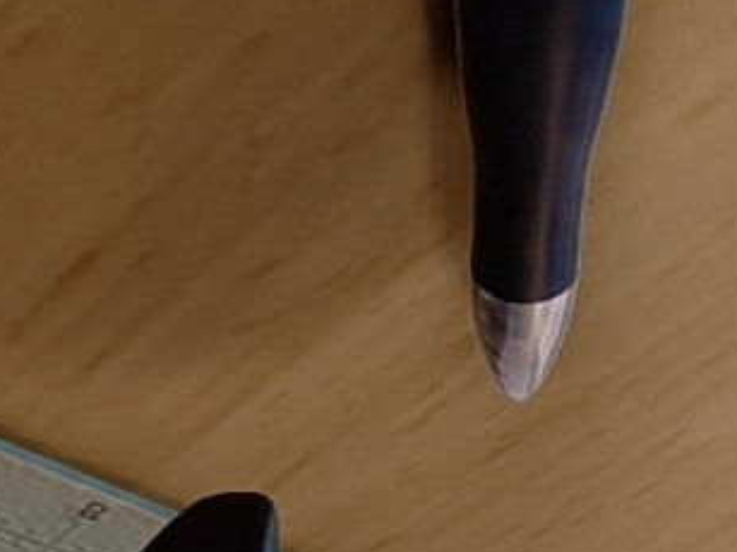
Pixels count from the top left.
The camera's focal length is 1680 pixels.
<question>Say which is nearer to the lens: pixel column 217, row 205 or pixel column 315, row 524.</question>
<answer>Pretty sure it's pixel column 217, row 205.</answer>
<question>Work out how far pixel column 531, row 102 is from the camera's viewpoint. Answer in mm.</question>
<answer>The camera is 121 mm from pixel column 531, row 102.</answer>
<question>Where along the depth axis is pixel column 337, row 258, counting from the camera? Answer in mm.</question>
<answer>I'd estimate 151 mm.</answer>
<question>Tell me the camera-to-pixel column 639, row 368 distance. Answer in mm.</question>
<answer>Pixel column 639, row 368 sits about 166 mm away.</answer>
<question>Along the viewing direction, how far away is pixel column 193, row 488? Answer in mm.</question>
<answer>Close to 177 mm.</answer>
